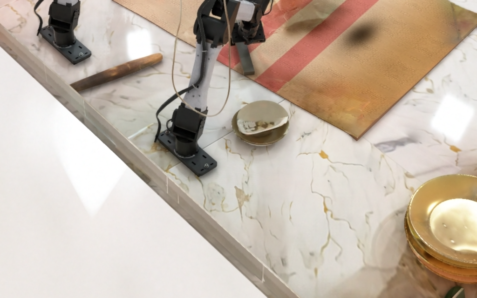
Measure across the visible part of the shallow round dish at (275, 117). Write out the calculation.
Actual size ≈ 10.7 cm
Opposite edges: (253, 102), (269, 133)
Size in the image = sqrt((269 - 253)^2 + (133 - 102)^2) = 35 px
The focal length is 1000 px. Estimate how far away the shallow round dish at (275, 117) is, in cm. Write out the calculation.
Distance from the camera = focal length * actual size / size in the image = 1000 * 10.7 / 35 = 305.7 cm
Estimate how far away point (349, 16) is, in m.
3.34
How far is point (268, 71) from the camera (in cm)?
314.0
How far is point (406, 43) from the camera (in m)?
3.25
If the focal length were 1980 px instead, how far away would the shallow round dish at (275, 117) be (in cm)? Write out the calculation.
Distance from the camera = focal length * actual size / size in the image = 1980 * 10.7 / 35 = 605.3 cm
